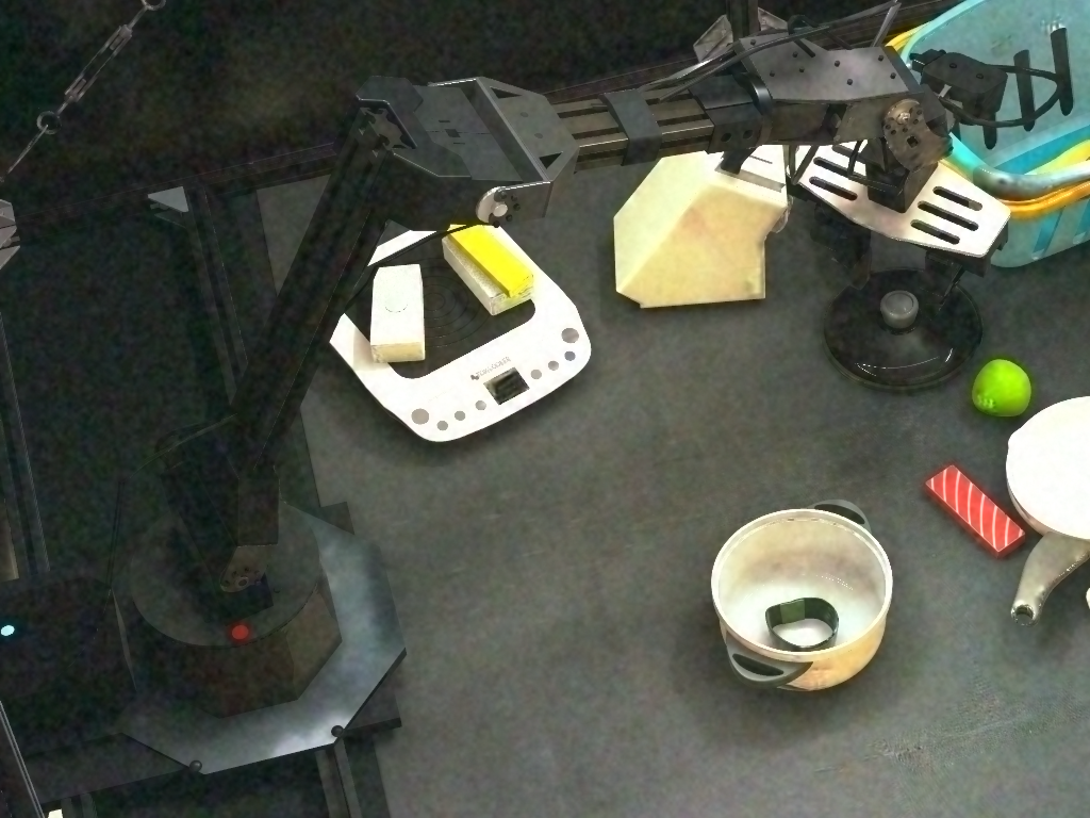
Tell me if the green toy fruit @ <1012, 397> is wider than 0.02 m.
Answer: Yes
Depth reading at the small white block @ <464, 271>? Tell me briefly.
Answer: 2.21 m.
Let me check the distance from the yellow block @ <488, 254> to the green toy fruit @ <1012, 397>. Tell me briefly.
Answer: 0.38 m
